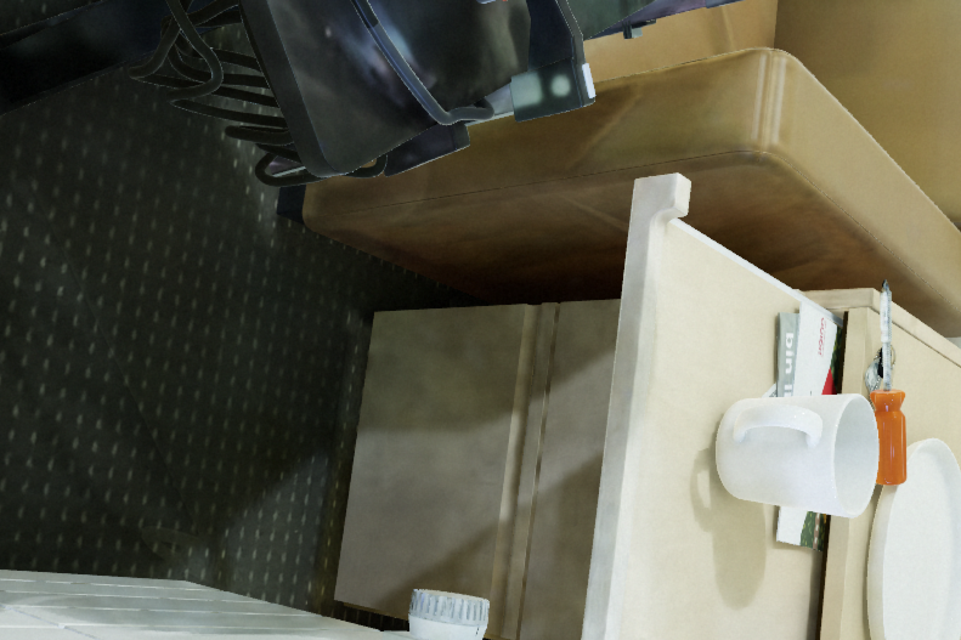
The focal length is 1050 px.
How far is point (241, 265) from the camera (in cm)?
133.7
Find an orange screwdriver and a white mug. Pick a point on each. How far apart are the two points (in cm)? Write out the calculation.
Orange screwdriver: pixel (894, 432), depth ≈ 96.2 cm
White mug: pixel (840, 479), depth ≈ 82.9 cm
Difference in the image plane ≈ 10.7 cm
Depth difference = 96.2 − 82.9 = 13.3 cm
Straight-line distance = √(difference in the image plane² + depth difference²) = √(10.7² + 13.3²) = 17.1 cm
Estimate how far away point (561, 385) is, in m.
1.175
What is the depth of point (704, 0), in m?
0.729
